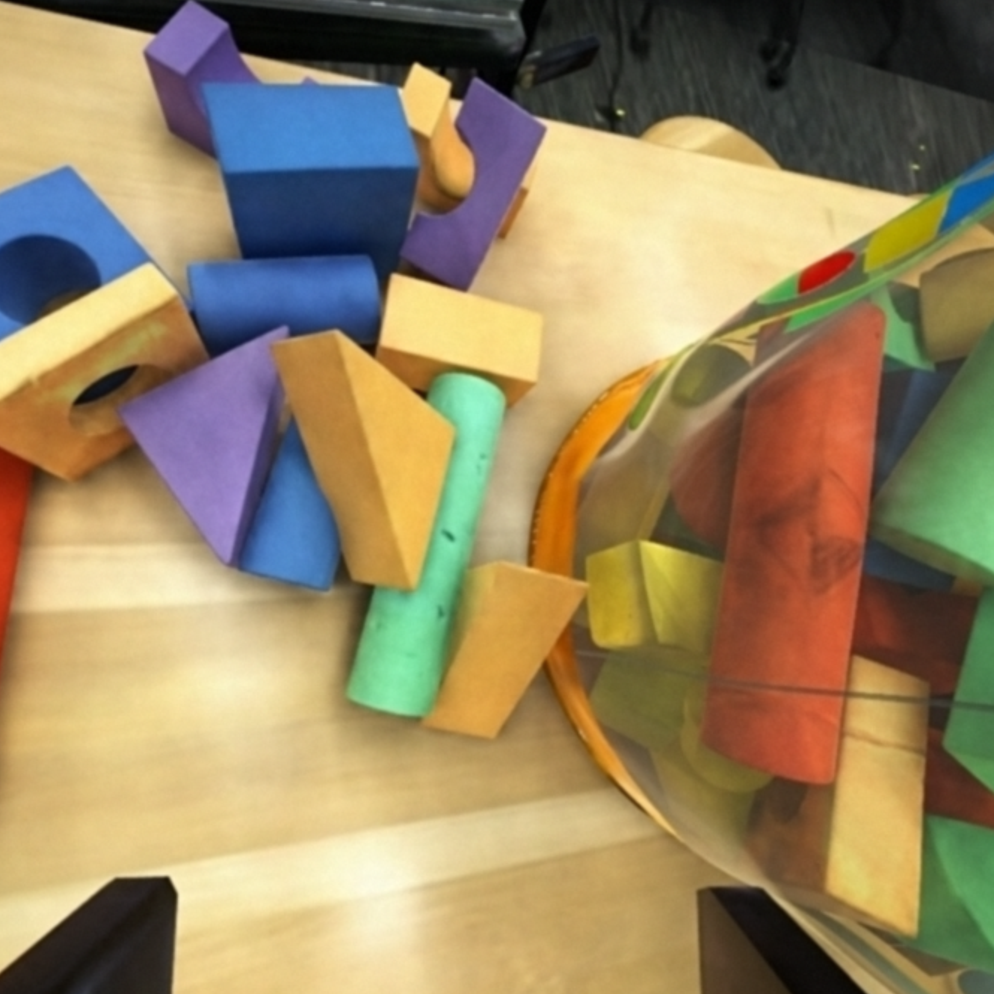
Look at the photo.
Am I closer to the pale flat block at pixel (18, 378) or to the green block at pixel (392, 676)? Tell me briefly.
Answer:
The green block, it's closer.
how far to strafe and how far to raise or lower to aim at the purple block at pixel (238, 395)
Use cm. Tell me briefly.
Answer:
Correction is 9.0 centimeters to the left and 11.6 centimeters up.
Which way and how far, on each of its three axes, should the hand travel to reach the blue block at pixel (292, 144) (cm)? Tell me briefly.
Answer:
6.2 centimeters to the left, 20.3 centimeters up and 10.7 centimeters forward to get there.
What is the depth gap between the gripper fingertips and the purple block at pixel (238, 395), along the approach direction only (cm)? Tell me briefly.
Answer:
Approx. 13.6 centimeters.
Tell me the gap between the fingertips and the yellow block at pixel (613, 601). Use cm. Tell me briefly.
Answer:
Distance is 15.9 centimeters.
